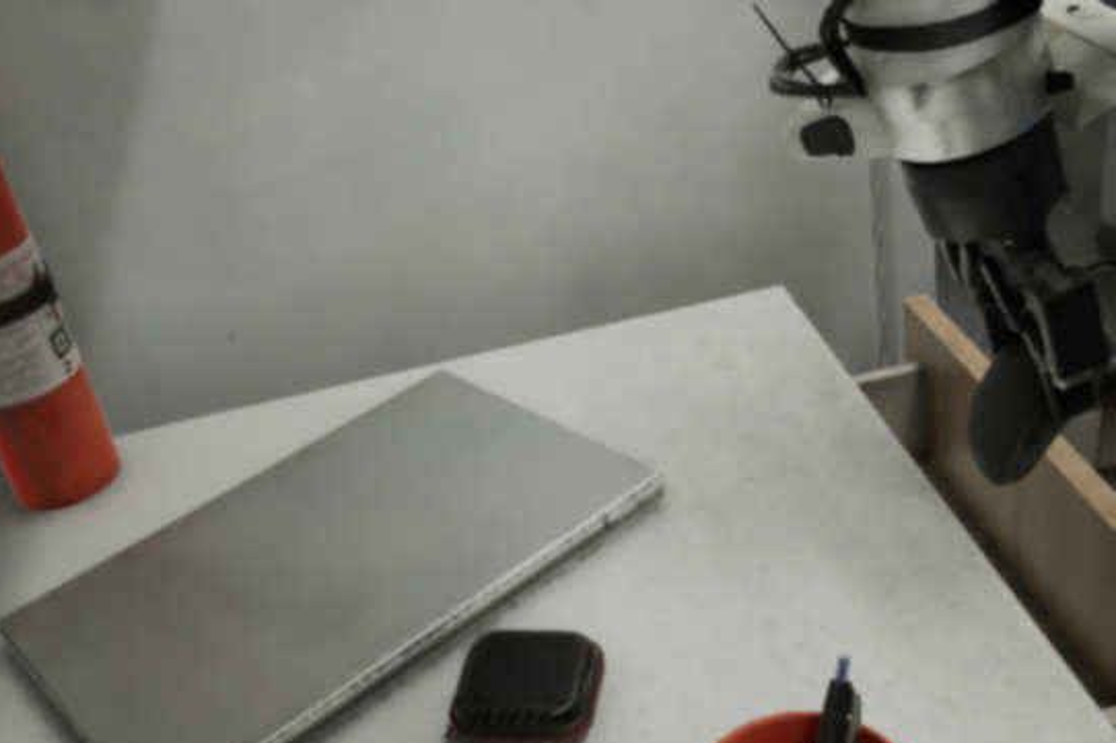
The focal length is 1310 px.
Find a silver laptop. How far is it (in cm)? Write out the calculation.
Location: (447, 462)
Opposite edges: (78, 733), (539, 415)
Span in pixels = sqrt((539 - 78)**2 + (733 - 415)**2) = 560 px
Actual span ~ 35.6 cm
Distance from the camera = focal length * actual span / span in pixels = 1310 * 35.6 / 560 = 83.3 cm
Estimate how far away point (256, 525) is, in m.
0.846
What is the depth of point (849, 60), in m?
0.618
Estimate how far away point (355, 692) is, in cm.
70.1
